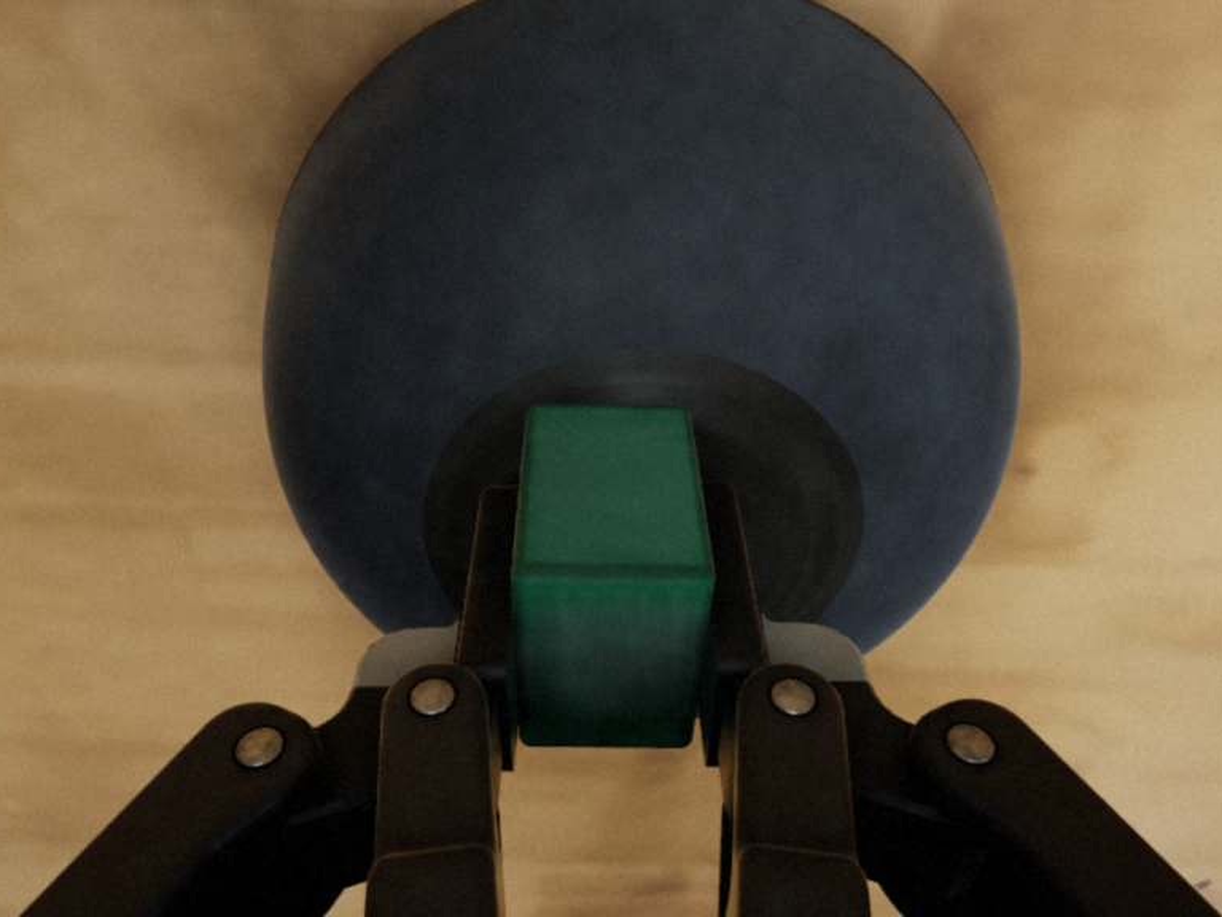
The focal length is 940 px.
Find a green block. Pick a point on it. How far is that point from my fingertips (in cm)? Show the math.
Where the fingertips would meet: at (607, 525), depth ~ 15.0 cm
Green block: at (600, 650), depth ~ 12.4 cm
Forward = object depth - fingertip depth = 12.4 - 15.0 = -2.6 cm
Right of the fingertips ~ -0.1 cm
Down from the fingertips ~ 1.5 cm
Straight-line distance = sqrt(forward**2 + right**2 + down**2) = sqrt((-2.6)**2 + (-0.1)**2 + 1.5**2) = 3.0 cm
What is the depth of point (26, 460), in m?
0.244
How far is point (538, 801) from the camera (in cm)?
32.7
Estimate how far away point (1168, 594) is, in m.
0.266
